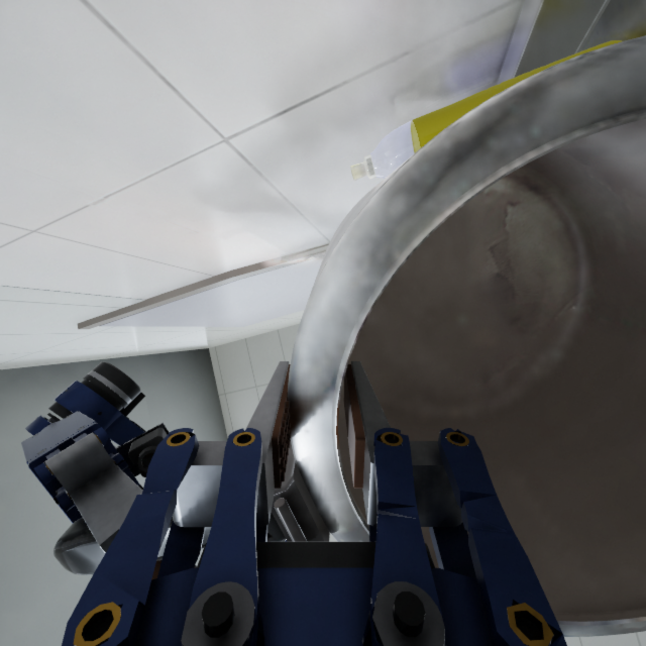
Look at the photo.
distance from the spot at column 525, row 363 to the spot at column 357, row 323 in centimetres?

28

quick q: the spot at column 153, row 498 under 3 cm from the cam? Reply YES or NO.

NO

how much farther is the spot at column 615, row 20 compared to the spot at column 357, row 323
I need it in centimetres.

17

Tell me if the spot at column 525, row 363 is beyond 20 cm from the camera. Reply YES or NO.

YES

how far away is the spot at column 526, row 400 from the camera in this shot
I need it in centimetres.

30

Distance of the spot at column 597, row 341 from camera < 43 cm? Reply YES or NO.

YES

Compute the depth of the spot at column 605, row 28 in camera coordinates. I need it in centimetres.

28

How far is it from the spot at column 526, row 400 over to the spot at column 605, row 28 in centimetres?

34

